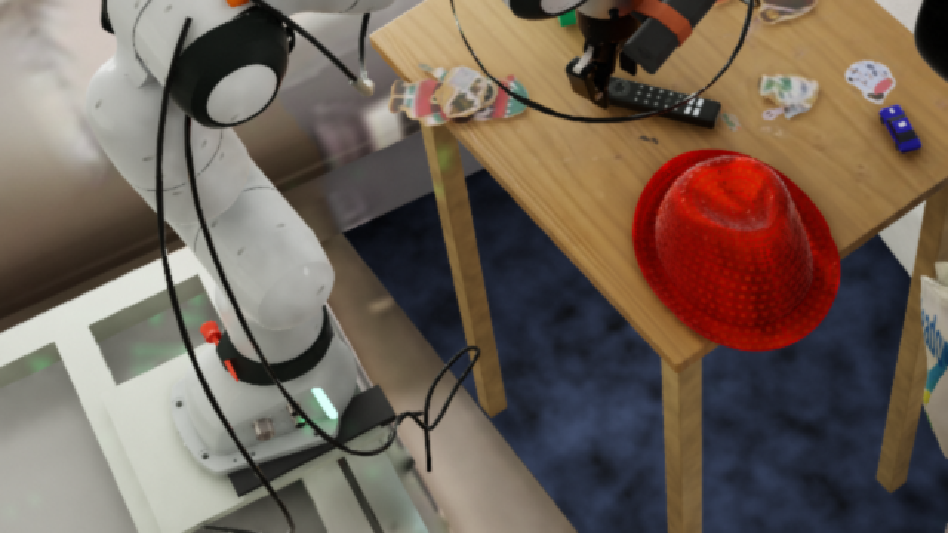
Prompt: Along whichever side is longest, how long is the small white cutout at pixel (790, 94)? [cm] Digits only.
Response: 7

Prompt: Jaw opening for the small cutout at pixel (464, 85)? [cm] Digits only.
Response: 5

Prompt: check: width of the red hat at pixel (729, 256) < 47 centimeters? (Y/N)
Response: Y

Prompt: please estimate depth for the small white cutout at pixel (790, 94)
[cm] Digits only.
Response: 216

